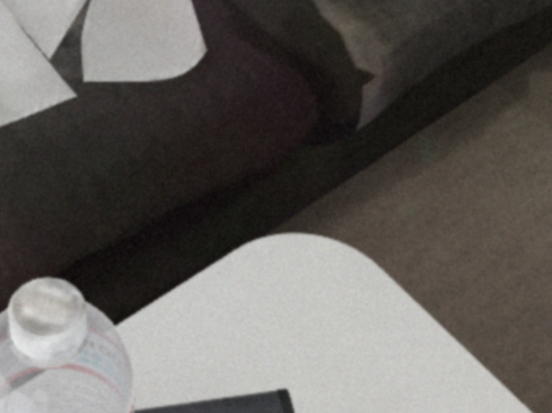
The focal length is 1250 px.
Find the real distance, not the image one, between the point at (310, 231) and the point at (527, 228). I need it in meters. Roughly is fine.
0.3
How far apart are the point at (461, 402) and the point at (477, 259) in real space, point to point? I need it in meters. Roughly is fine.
1.0
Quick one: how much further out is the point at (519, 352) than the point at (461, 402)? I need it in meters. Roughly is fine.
0.9
